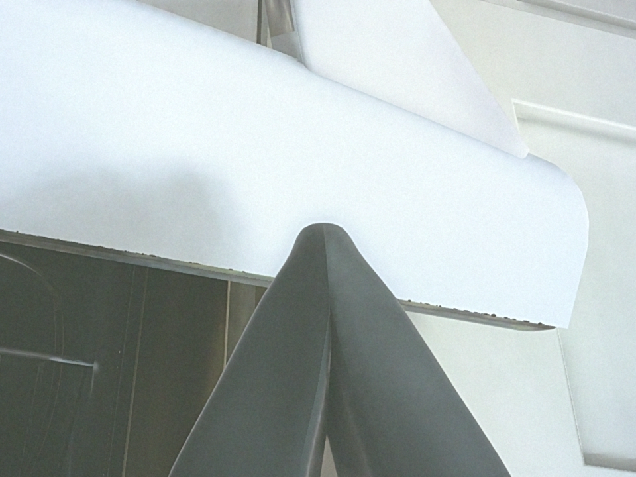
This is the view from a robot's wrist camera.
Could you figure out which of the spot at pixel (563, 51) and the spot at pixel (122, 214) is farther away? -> The spot at pixel (563, 51).
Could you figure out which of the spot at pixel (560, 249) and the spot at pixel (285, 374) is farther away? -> The spot at pixel (560, 249).
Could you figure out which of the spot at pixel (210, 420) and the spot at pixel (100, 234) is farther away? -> The spot at pixel (100, 234).
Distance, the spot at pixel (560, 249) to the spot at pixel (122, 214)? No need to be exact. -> Approximately 3 inches.
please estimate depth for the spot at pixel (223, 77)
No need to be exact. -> Approximately 7 inches.
